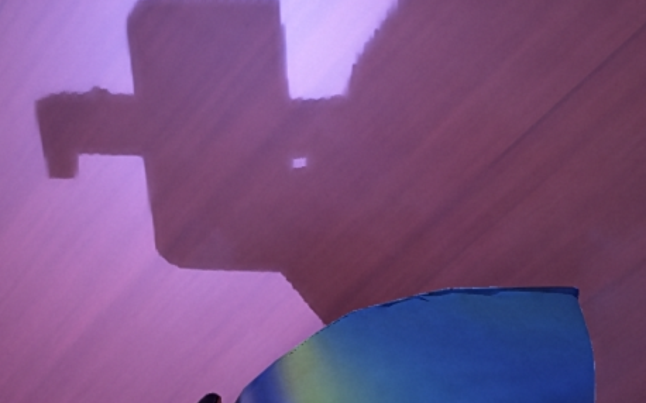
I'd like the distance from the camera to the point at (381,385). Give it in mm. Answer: 109 mm
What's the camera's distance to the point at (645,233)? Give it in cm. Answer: 16.4 cm
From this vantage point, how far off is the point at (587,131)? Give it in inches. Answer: 6.0 in
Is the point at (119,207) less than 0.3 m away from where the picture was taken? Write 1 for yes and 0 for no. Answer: 1
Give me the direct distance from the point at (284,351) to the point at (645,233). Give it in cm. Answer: 8.8 cm
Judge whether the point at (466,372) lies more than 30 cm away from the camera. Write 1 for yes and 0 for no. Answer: 0
